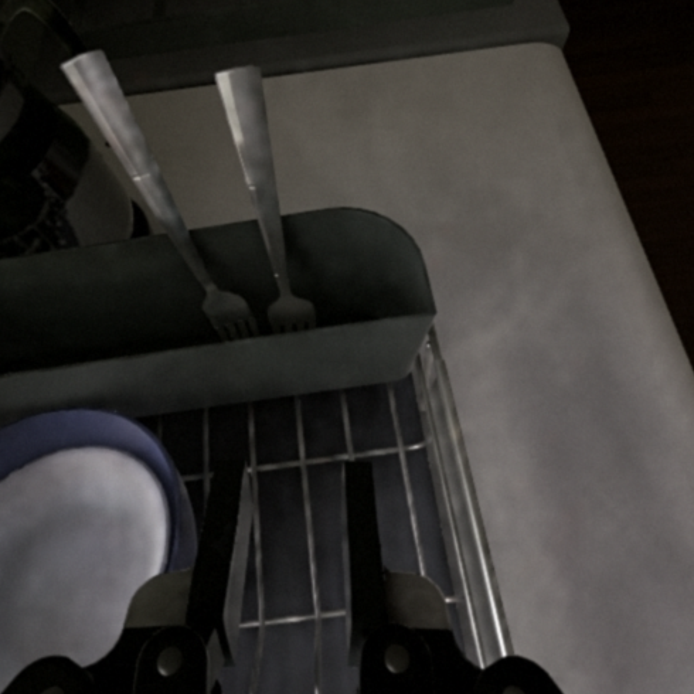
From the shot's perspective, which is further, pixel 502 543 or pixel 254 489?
pixel 502 543

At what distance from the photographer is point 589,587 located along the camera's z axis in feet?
1.07

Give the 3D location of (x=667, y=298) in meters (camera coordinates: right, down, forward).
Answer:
(0.854, -0.131, 1.412)

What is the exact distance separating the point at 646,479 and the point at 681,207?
1.49 meters

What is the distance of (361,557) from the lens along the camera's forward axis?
0.340ft

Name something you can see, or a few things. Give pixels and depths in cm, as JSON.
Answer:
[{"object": "dish rack", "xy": [442, 414], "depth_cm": 28.0}, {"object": "fork", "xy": [108, 94], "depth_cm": 20.9}]

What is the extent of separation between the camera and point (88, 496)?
0.30 m

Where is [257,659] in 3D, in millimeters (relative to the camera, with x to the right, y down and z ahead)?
(-46, 156, 257)

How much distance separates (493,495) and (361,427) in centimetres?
9.9

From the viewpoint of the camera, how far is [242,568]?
0.386 ft

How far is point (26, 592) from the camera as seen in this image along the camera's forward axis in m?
0.27

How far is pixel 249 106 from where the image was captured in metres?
0.22

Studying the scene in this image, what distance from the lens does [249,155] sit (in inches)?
9.15

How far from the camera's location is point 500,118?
1.606 feet

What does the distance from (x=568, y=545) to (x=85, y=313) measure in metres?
0.34

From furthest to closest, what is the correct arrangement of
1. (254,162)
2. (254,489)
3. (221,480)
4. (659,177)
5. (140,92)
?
(659,177), (140,92), (254,489), (254,162), (221,480)

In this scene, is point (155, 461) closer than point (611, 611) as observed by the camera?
Yes

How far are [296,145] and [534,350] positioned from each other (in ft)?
0.95
